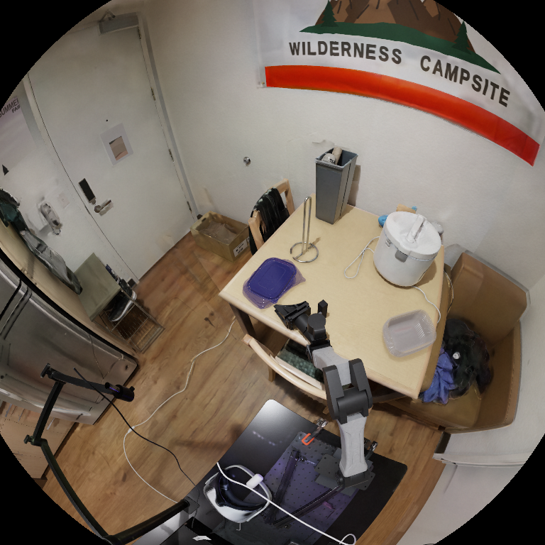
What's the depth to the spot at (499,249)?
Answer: approx. 75.3 cm
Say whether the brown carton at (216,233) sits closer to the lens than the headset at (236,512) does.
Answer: no
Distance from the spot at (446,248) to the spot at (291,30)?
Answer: approx. 148.3 cm
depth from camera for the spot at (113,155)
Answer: approx. 124.1 cm
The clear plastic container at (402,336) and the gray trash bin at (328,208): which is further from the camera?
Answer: the gray trash bin
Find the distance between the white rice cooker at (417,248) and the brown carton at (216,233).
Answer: approx. 178.4 cm
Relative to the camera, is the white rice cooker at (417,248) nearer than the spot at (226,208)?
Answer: yes
